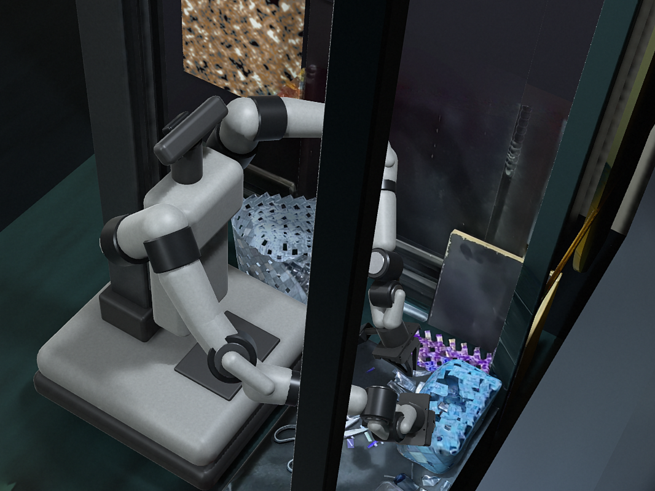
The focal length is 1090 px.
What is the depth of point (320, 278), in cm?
94.7
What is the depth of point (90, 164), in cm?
304.0
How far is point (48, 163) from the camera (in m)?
3.025
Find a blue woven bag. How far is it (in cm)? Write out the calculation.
Location: (446, 454)
Endpoints: (419, 464), (473, 366)
Apparent size = √((473 − 419)² + (464 − 366)²) = 112 px
Actual size ≈ 24.0 cm
Depth = focal length × actual size / apparent size = 1090 × 24.0 / 112 = 233.6 cm
